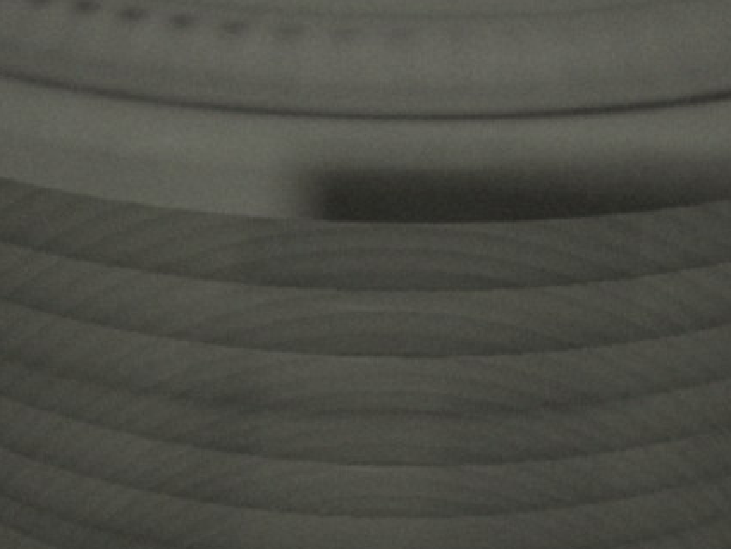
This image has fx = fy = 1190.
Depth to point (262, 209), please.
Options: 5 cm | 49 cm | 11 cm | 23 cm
5 cm
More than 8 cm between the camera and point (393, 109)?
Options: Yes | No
No
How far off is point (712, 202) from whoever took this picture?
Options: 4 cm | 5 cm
5 cm
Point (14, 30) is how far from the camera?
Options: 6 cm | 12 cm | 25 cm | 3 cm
6 cm
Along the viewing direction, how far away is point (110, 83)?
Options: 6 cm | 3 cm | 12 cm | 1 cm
6 cm
